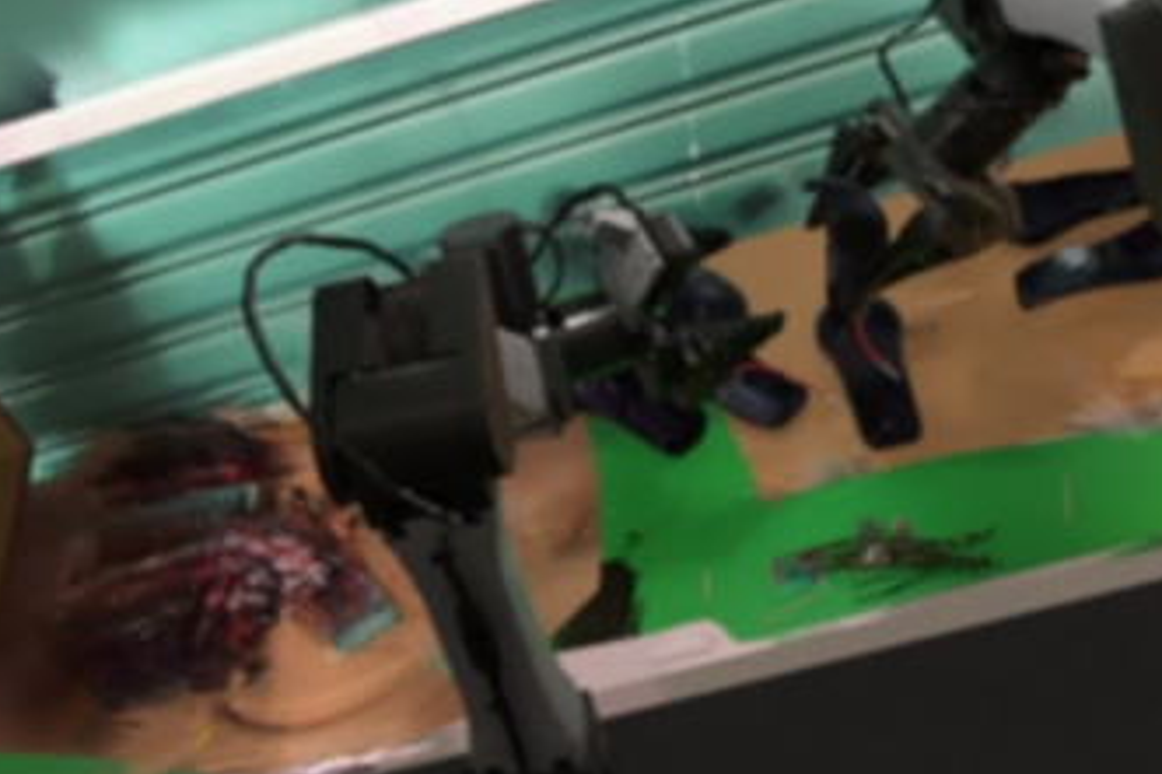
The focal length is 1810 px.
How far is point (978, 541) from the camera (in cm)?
121.7
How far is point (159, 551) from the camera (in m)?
1.423
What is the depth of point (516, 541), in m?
1.347
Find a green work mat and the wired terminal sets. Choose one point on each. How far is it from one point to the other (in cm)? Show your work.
Green work mat: pixel (677, 502), depth ≈ 133.0 cm
Wired terminal sets: pixel (796, 576), depth ≈ 123.6 cm
Gap across the image ≈ 7.5 cm
Depth gap = 133.0 − 123.6 = 9.4 cm
Total distance = √(gap across the image² + depth gap²) = √(7.5² + 9.4²) = 12.0 cm
